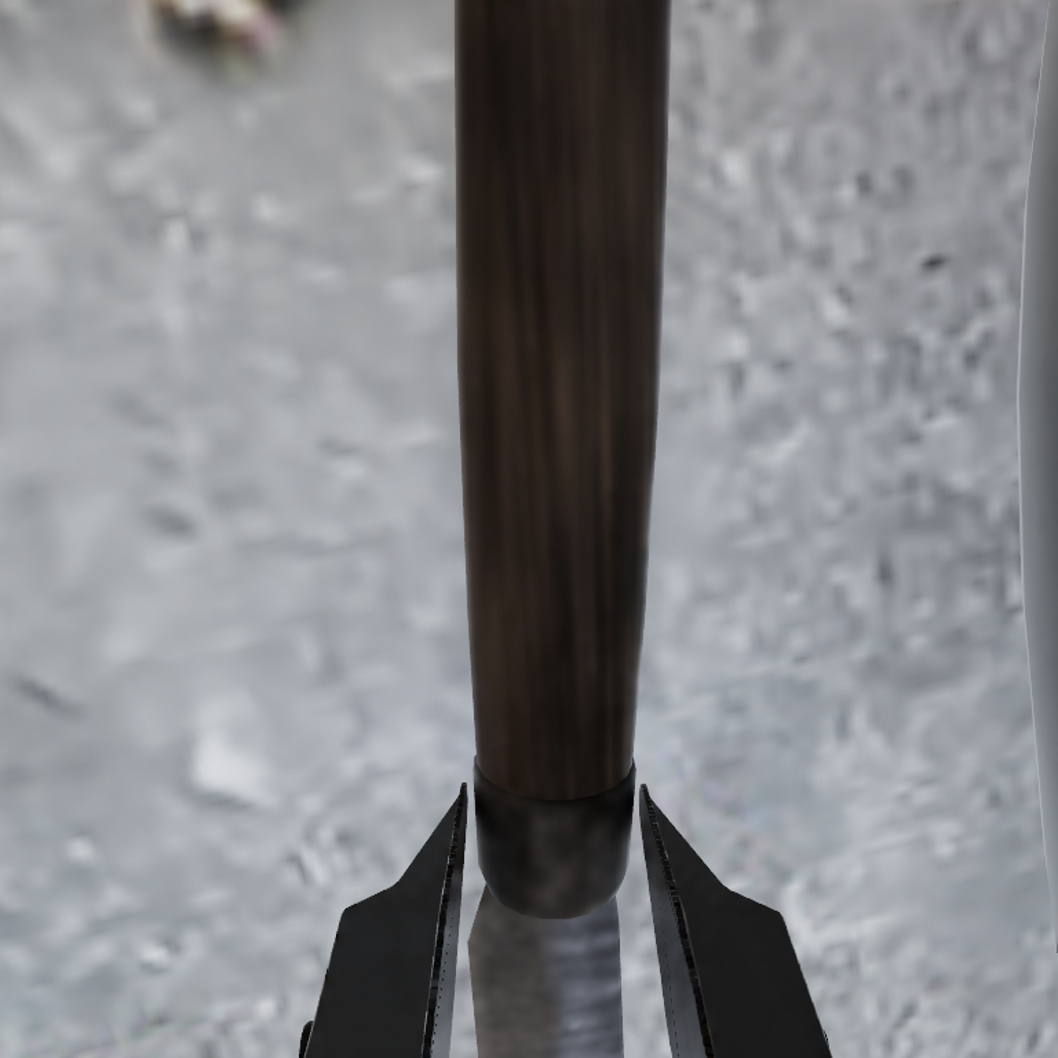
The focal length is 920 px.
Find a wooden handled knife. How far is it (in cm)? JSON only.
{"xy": [548, 555], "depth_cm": 11.5}
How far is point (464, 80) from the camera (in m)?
0.106
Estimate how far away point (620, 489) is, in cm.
11.5
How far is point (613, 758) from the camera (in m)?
0.127
